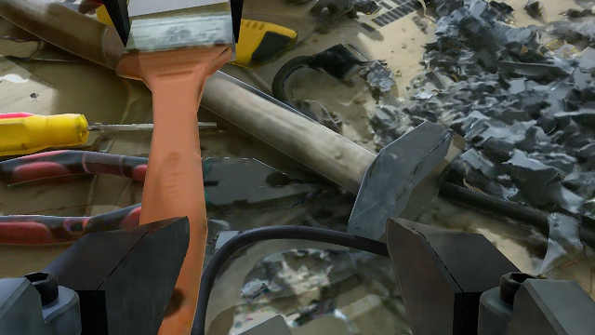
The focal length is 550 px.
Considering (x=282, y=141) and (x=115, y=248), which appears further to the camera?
(x=282, y=141)

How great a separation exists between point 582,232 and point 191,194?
223mm

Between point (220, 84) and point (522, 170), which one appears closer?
point (522, 170)

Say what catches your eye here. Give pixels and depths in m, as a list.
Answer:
- grey shard (561, 230): 0.294 m

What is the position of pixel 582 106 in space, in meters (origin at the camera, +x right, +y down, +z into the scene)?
(0.183, -0.039, 0.351)

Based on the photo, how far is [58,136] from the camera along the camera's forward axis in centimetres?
33.1

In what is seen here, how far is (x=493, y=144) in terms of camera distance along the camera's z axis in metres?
0.332

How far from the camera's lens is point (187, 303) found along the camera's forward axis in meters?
0.157

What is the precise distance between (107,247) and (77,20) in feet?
1.103

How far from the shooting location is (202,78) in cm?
21.7

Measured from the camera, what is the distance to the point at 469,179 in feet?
1.054

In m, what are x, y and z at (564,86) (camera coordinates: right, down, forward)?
(0.176, -0.054, 0.360)

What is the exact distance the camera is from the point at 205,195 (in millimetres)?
311

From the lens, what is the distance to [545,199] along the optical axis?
0.305 metres

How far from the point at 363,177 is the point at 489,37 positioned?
0.180 m

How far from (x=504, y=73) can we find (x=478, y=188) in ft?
0.327

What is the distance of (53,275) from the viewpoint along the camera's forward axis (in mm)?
72

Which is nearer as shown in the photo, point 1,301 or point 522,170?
point 1,301
